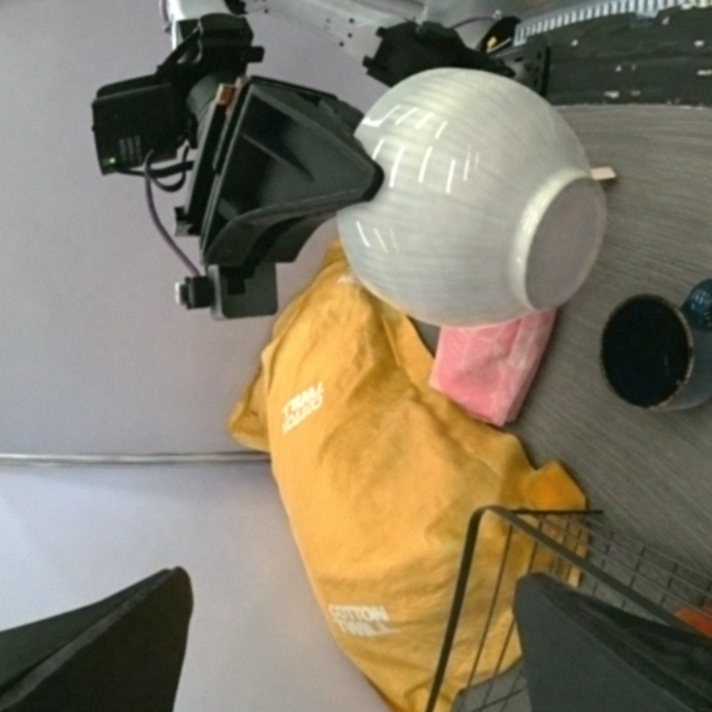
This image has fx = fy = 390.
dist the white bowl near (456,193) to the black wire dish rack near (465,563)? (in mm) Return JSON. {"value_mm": 258}
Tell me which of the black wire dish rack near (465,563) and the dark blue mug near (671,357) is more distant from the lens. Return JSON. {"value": "black wire dish rack"}
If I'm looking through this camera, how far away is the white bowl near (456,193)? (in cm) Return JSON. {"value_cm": 11.2}
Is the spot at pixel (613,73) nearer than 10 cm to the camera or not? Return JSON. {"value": false}
